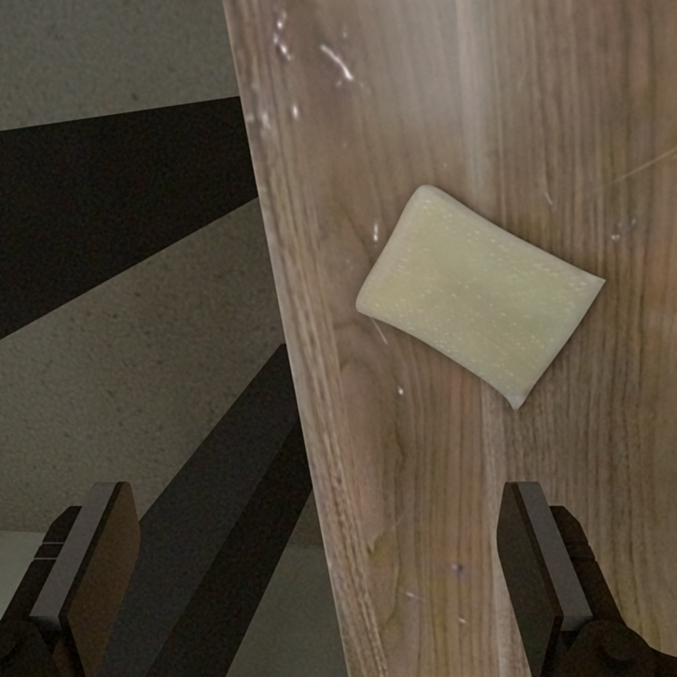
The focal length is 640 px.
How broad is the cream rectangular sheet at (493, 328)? 0.071 meters.
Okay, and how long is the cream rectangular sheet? 0.101 meters.
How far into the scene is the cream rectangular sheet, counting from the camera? 0.325 meters.
